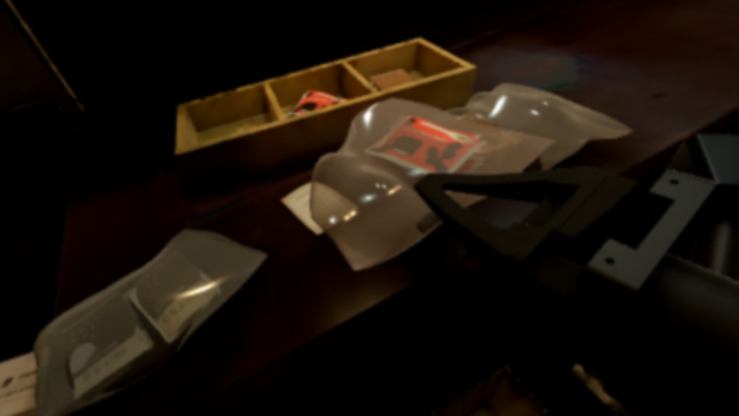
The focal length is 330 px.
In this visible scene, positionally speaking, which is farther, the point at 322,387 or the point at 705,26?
the point at 322,387

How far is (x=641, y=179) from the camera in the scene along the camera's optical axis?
4.116ft

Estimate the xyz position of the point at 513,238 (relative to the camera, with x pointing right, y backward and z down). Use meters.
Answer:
(0.053, -0.149, 0.012)

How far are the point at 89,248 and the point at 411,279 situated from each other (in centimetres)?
30.9

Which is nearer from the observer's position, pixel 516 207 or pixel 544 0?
pixel 516 207

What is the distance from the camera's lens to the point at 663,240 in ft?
0.419

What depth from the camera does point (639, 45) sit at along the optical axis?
0.521 m

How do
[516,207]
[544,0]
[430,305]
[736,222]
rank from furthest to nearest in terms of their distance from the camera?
[430,305], [544,0], [516,207], [736,222]

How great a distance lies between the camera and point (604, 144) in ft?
1.213

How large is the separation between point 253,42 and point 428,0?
405mm

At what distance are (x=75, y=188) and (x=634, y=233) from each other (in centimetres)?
51.8

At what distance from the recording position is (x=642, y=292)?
0.142m

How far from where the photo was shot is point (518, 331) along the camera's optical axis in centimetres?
17.1

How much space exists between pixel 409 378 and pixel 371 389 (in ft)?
0.355

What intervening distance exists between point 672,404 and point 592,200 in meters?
0.073

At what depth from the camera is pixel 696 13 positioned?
1.924 feet

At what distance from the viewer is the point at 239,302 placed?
0.791 ft

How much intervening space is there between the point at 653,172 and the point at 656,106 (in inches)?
38.10

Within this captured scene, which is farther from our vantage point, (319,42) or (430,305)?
(430,305)

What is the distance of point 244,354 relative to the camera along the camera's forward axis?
0.701 ft

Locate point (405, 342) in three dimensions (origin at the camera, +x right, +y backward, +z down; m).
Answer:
(0.075, -1.018, 0.396)

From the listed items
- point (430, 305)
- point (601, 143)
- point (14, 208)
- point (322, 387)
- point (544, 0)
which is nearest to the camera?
point (601, 143)

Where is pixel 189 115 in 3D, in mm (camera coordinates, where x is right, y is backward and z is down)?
(-237, -377, -118)
